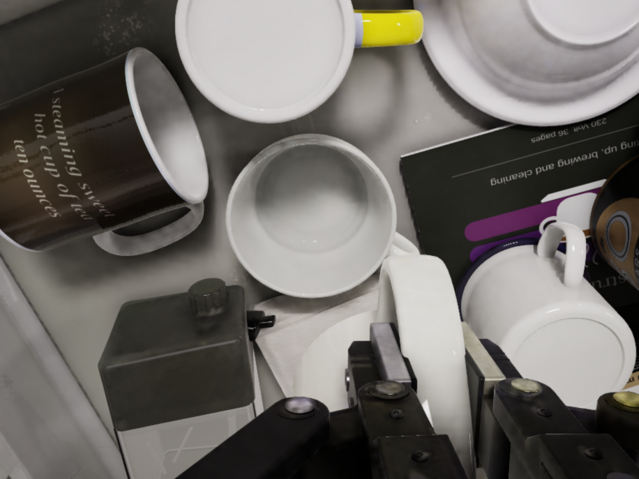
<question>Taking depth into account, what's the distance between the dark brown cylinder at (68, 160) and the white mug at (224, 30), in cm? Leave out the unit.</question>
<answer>10.2</answer>
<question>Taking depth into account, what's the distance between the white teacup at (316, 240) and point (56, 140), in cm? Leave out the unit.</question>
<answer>17.2</answer>
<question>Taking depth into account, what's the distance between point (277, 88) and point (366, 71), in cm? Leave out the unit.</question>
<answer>10.7</answer>
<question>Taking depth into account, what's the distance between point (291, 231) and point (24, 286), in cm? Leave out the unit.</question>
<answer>19.3</answer>
